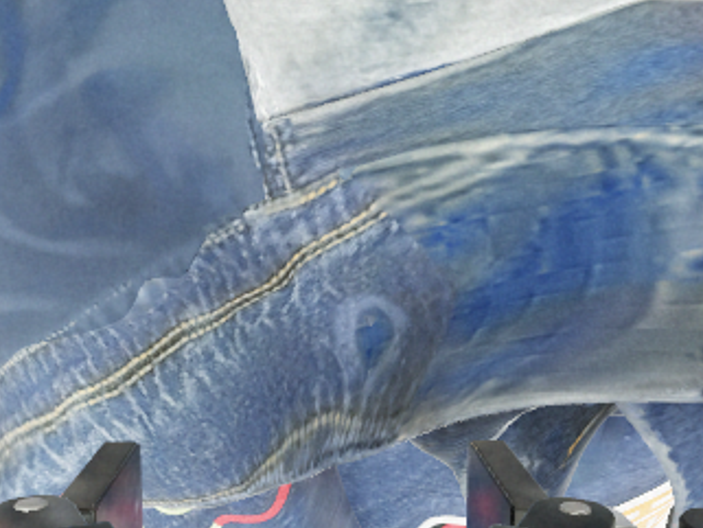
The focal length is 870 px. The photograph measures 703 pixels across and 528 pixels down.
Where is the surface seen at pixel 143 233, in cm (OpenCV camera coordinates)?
(-5.9, -0.9, 24.3)

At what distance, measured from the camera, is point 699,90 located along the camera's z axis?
22.9 centimetres

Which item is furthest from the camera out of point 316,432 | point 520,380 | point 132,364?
point 132,364

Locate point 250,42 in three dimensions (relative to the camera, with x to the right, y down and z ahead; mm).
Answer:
(-27, -58, 229)

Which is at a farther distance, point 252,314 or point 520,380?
point 252,314

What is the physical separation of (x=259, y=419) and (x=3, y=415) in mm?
98

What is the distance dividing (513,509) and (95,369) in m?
0.165

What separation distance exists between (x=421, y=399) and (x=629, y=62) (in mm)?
107

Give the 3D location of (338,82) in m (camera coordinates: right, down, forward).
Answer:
(-0.004, -0.048, 0.231)

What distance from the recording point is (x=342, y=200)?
0.228 meters

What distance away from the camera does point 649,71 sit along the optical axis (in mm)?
232

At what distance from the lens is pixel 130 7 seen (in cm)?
22.6

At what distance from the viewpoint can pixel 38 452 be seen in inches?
10.59

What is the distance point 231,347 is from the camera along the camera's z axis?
243mm

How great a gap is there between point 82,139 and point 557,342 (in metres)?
0.133

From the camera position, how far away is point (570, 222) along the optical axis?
0.220 metres

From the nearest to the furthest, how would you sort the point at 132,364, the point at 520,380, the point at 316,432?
the point at 520,380 < the point at 316,432 < the point at 132,364

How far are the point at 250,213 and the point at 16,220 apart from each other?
0.218 feet

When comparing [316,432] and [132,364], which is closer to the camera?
[316,432]

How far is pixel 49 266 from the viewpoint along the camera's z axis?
248 millimetres

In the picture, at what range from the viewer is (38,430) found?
0.888 feet

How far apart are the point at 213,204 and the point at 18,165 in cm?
5.3
